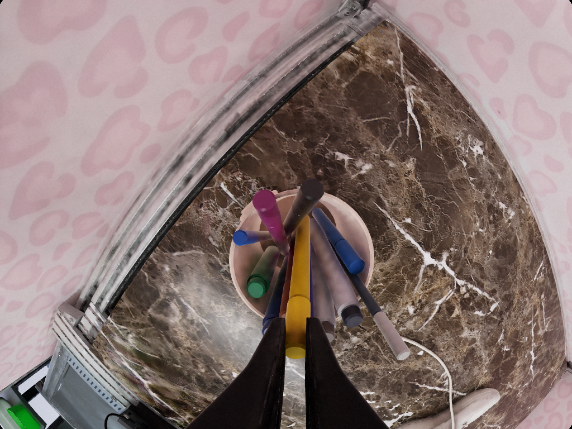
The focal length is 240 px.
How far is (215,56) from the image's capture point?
221 mm

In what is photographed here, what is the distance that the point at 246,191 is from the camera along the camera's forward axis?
0.26 metres

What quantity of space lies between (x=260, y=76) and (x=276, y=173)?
0.483 feet

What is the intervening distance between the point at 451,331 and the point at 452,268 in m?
0.10

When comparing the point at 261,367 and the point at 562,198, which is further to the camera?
the point at 562,198

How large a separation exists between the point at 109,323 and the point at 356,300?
36.5cm

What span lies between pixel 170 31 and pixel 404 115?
25.8 centimetres

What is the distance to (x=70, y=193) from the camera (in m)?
0.19

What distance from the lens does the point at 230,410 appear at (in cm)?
4.4

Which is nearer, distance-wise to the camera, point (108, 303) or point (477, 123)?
point (477, 123)

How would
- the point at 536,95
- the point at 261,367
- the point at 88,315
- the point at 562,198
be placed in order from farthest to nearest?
the point at 88,315, the point at 562,198, the point at 536,95, the point at 261,367

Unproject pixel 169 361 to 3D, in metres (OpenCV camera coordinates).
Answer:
(-0.169, 0.213, 0.283)

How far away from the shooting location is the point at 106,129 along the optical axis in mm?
179

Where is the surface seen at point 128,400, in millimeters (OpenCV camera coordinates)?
(-304, 360, 306)

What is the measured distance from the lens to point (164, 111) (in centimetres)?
23.5

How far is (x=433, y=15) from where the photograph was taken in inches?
8.01

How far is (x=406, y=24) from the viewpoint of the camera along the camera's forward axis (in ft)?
0.83
